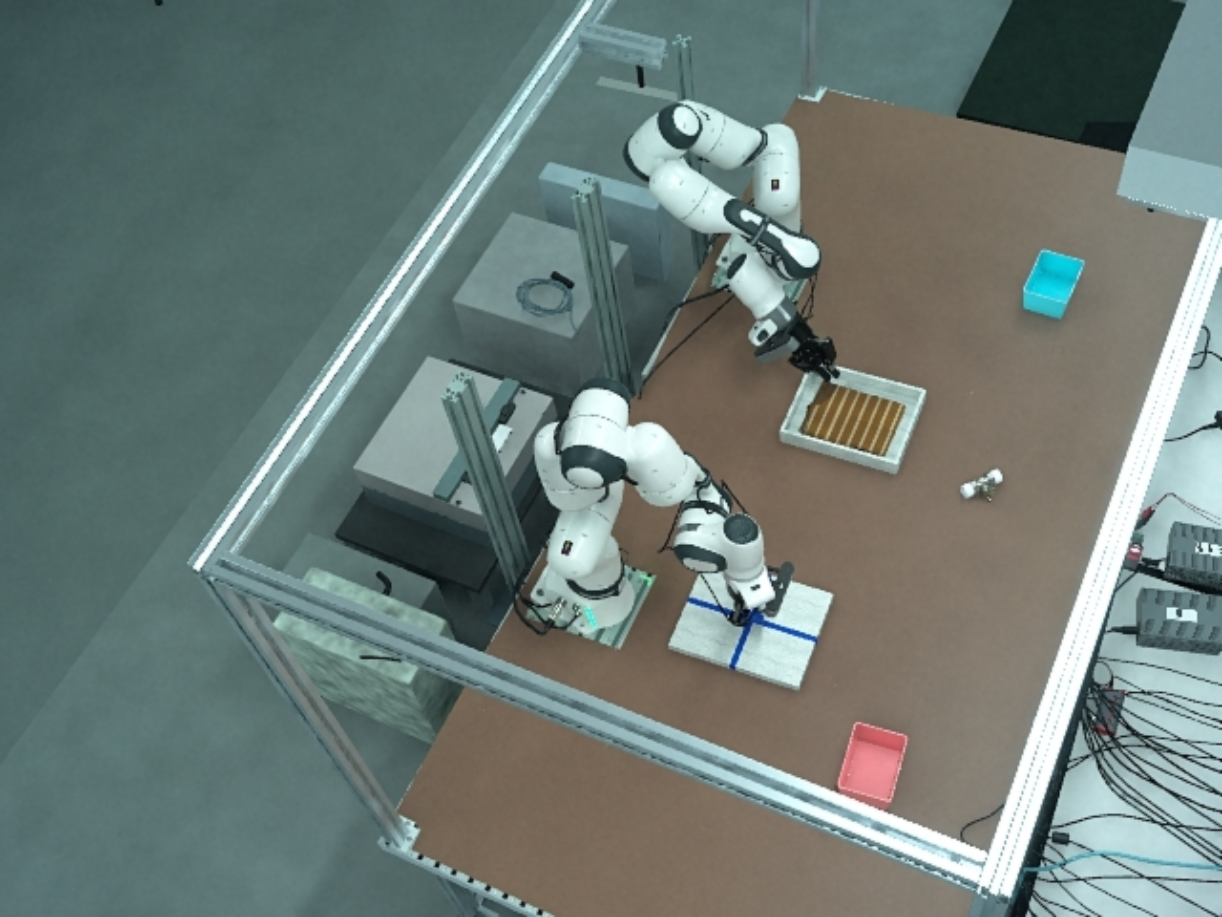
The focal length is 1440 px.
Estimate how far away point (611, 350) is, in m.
3.940
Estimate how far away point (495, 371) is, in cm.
461.2
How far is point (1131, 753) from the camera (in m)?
2.905
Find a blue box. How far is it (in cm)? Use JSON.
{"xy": [1043, 295], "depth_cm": 359.0}
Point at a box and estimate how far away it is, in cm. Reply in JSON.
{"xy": [913, 396], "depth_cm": 344.8}
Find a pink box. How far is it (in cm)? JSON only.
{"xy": [883, 757], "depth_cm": 296.9}
